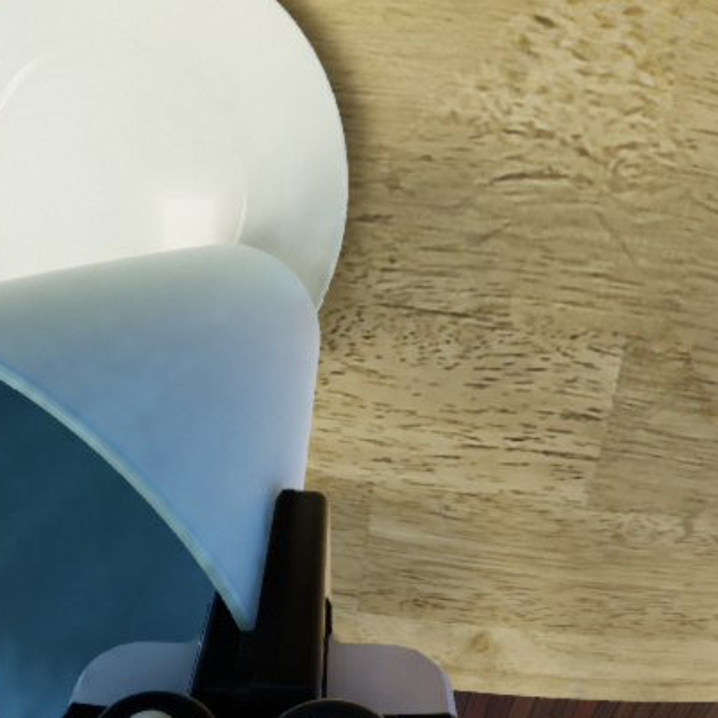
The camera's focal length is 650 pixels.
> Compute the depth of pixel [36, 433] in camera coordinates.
In this image, the depth of pixel [36, 433] is roughly 139 mm.
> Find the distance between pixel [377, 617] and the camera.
Pixel [377, 617] is at a depth of 258 mm.
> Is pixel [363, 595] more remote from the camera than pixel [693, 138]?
yes
